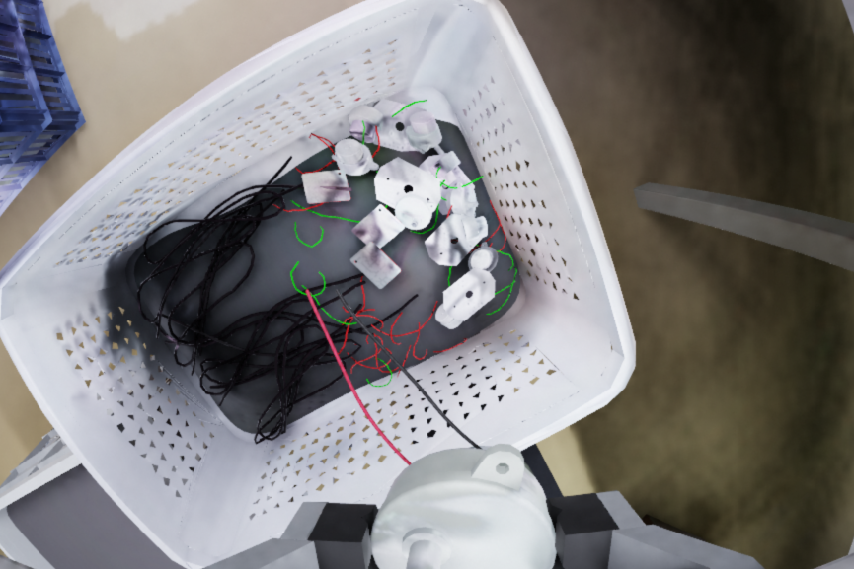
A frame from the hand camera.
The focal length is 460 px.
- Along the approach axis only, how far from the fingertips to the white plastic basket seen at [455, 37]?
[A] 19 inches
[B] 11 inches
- [B] 11 inches
